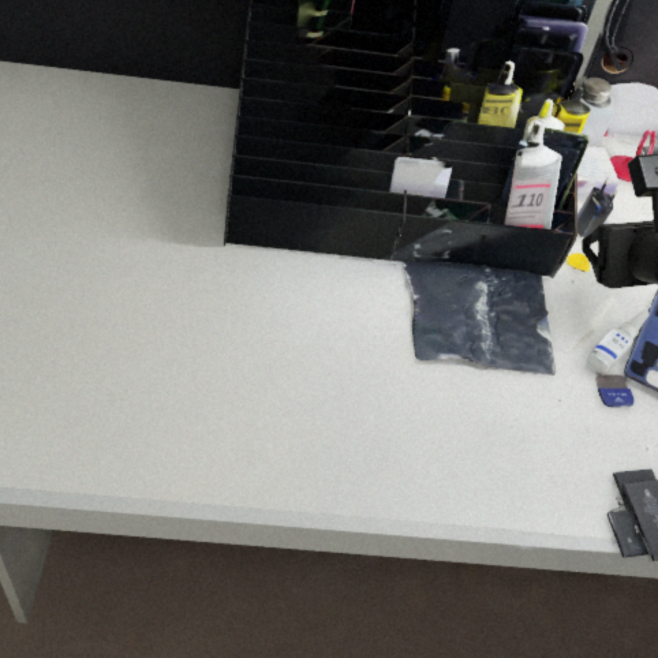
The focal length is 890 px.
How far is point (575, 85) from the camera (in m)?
1.098
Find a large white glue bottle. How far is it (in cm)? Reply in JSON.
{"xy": [527, 169], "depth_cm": 99.1}
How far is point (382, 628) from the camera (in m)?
1.570
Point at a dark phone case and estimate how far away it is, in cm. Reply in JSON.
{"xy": [464, 44], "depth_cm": 106.9}
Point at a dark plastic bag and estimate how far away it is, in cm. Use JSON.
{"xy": [456, 318], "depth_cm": 102.9}
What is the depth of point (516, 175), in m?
1.002
